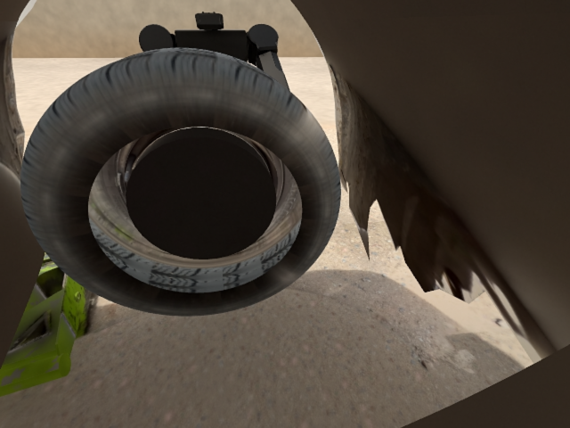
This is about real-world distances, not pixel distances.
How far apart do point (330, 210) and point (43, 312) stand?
0.933m

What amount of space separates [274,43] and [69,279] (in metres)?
1.103

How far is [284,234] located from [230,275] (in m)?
0.234

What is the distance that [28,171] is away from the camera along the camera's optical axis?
438mm

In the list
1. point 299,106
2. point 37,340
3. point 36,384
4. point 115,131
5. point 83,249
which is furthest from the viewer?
point 37,340

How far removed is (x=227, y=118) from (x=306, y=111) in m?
0.152

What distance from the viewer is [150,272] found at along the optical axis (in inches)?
32.13

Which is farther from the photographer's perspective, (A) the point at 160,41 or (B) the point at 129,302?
(A) the point at 160,41

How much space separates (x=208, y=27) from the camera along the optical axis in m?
0.932

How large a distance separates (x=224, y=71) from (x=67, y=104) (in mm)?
243

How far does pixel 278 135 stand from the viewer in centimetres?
49.2

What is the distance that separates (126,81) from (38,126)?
16.1 cm

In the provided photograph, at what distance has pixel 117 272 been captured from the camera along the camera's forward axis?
0.595 metres

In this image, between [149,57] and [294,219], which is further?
[294,219]

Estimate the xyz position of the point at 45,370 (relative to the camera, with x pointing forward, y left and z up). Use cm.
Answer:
(68.8, 62.3, -40.7)

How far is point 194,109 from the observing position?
43.5 centimetres

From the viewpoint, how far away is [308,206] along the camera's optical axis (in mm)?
611

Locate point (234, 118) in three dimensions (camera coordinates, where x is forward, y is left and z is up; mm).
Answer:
(458, 87, 166)

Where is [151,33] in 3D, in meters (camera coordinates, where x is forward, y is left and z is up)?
(0.959, 0.483, 0.654)

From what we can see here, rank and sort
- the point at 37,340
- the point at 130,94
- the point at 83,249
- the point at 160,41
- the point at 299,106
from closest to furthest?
the point at 130,94 < the point at 299,106 < the point at 83,249 < the point at 37,340 < the point at 160,41

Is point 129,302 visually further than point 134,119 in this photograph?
Yes

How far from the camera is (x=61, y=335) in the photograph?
742 millimetres

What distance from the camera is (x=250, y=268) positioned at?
91.0 cm
